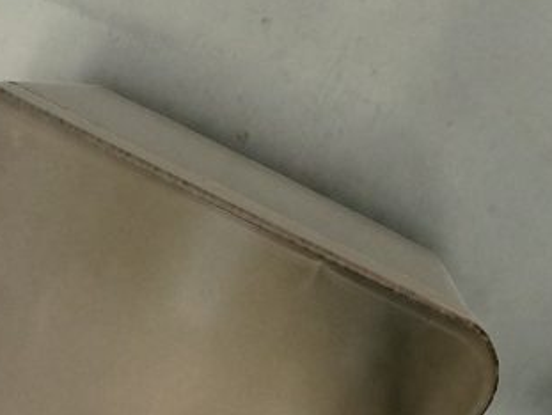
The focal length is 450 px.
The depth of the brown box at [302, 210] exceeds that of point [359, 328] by 0.03 m.
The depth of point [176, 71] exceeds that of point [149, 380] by 0.05 m.
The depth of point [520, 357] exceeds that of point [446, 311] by 0.07 m.
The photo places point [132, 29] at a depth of 0.17 m.
